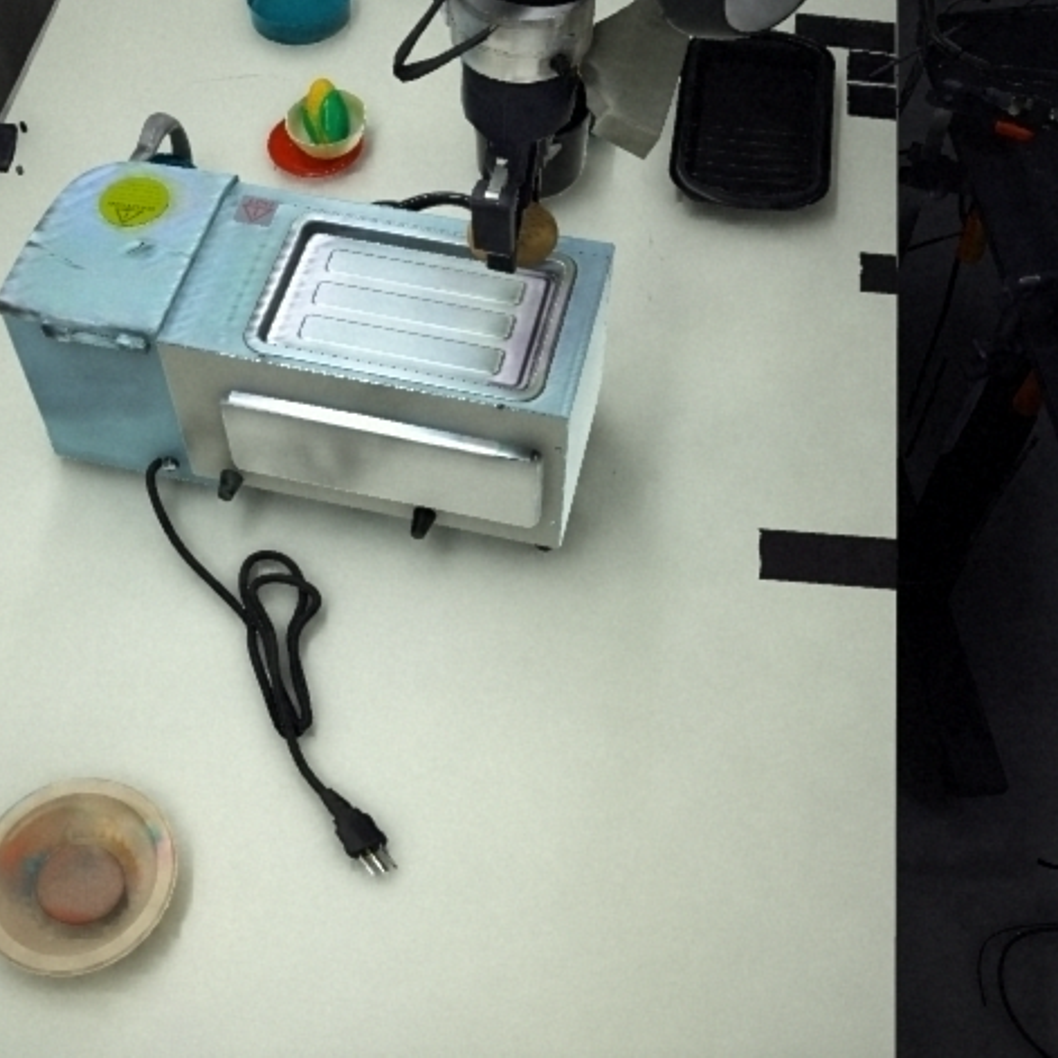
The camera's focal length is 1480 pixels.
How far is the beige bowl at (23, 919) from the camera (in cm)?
108.9
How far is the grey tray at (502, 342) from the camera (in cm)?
114.0
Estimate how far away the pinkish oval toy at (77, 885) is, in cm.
105.2
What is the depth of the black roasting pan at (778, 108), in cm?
145.2
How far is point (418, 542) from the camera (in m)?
1.24
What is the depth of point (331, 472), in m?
1.16
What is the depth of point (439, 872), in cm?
108.5
